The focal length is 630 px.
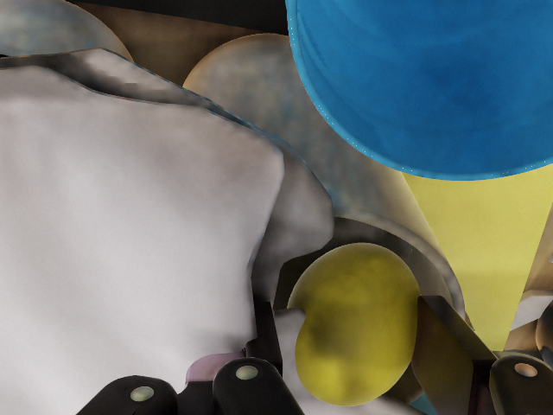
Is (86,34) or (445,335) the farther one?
(86,34)

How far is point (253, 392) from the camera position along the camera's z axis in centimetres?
11.0

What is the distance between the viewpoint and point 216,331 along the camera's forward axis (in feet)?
0.448

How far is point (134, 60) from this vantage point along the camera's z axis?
0.244 m

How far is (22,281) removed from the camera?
0.161 metres

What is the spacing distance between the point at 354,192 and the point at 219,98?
6.6 centimetres

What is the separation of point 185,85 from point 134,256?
0.374 feet

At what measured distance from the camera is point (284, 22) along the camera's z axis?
0.227 meters

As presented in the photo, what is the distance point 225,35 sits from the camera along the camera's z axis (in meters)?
0.240

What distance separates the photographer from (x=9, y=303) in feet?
0.553

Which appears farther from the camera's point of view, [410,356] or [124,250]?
[410,356]

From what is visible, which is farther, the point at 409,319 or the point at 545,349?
the point at 545,349

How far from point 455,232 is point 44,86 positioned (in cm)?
17.9

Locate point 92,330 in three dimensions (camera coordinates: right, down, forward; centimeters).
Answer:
(-4.6, 3.1, 15.8)

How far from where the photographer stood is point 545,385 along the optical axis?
0.115 metres

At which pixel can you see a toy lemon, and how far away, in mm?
(360, 354), 156 mm

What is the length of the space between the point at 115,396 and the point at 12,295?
0.238 feet

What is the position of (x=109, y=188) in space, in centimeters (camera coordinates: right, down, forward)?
(-3.6, -0.4, 13.6)
